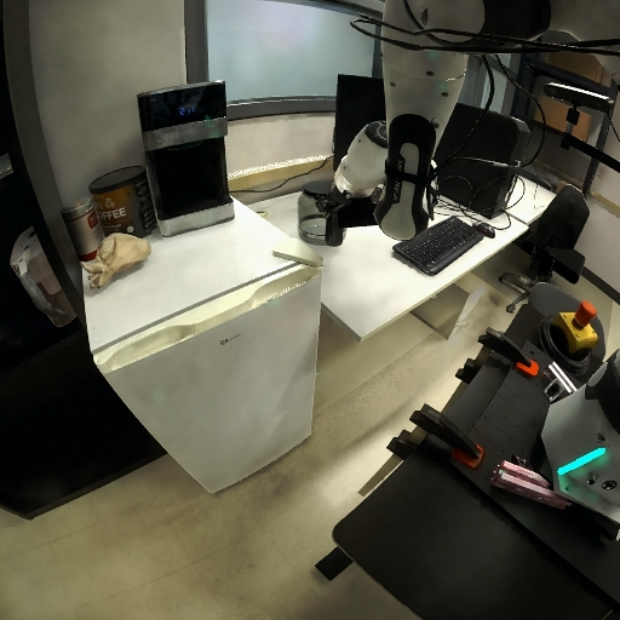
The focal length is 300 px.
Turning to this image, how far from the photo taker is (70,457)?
0.923 metres

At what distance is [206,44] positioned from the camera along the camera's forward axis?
676 mm

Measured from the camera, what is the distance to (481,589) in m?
0.199

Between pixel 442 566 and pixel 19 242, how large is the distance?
0.954m

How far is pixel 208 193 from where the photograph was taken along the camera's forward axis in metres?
0.791

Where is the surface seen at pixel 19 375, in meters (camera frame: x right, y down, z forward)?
(-1.073, 0.244, 0.743)

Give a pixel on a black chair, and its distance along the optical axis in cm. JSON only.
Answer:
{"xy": [564, 234], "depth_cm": 115.8}

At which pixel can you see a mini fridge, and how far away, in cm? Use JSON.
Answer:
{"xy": [242, 361], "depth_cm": 61.6}

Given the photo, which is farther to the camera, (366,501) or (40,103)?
(40,103)

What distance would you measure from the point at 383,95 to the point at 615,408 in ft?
3.552

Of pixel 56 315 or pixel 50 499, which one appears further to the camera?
pixel 50 499

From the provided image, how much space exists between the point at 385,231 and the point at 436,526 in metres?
0.457

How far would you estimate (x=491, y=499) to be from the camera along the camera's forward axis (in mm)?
274

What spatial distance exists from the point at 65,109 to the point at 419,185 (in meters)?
0.872

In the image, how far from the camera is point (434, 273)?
2.738ft

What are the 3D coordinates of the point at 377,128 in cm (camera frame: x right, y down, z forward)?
(11.1, -29.9, 43.4)

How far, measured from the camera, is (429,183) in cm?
39.4

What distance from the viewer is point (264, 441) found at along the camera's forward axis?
3.005ft

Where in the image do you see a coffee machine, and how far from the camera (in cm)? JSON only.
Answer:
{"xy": [176, 159], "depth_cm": 70.8}
